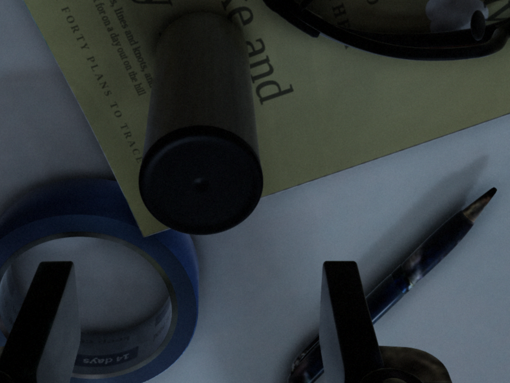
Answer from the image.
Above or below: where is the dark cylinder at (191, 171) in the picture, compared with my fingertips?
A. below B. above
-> B
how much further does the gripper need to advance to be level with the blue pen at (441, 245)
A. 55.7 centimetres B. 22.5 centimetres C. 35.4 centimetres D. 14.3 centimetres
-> D
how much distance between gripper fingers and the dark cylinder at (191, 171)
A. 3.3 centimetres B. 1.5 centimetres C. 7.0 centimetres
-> A
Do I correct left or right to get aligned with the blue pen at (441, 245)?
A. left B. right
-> B
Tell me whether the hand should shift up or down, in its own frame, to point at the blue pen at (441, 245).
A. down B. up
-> A
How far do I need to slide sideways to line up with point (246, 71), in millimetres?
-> right by 12 millimetres
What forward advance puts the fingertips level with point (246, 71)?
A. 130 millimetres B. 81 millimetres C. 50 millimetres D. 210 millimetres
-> B
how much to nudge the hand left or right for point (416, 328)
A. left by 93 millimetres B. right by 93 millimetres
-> B
